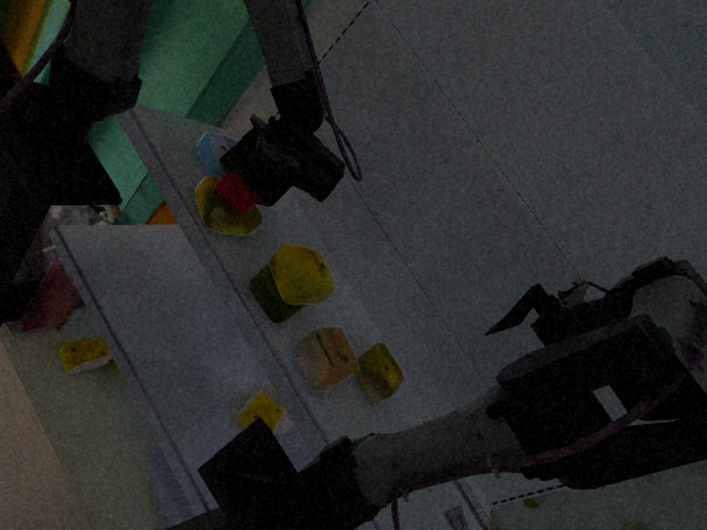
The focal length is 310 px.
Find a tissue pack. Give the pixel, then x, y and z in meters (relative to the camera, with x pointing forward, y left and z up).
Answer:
(328, 367), at (0.560, 0.043, -0.181)

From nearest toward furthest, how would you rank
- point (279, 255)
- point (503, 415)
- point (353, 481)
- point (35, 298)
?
point (503, 415) < point (353, 481) < point (279, 255) < point (35, 298)

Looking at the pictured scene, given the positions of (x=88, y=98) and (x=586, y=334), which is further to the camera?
(x=88, y=98)

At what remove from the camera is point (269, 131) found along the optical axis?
0.454m

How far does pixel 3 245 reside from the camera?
0.594 metres

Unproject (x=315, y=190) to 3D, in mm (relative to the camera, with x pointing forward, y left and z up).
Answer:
(491, 58, 117)

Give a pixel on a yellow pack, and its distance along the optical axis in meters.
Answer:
(72, 351), 1.163 meters

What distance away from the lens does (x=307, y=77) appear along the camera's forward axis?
0.393m

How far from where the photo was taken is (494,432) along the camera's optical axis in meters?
0.259

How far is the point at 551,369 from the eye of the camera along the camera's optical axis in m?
0.228

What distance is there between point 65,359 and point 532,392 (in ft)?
4.752

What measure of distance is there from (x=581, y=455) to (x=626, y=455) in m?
0.028

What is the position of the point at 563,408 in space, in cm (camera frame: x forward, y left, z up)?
(22.5, -16.0, -11.0)

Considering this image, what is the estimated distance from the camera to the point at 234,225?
633 mm

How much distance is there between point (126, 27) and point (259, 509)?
59.6 cm

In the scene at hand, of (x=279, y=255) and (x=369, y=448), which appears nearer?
(x=369, y=448)

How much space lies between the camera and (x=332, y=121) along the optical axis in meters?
0.409

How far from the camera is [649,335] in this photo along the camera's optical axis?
0.650 ft

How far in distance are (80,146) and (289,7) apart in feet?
1.230
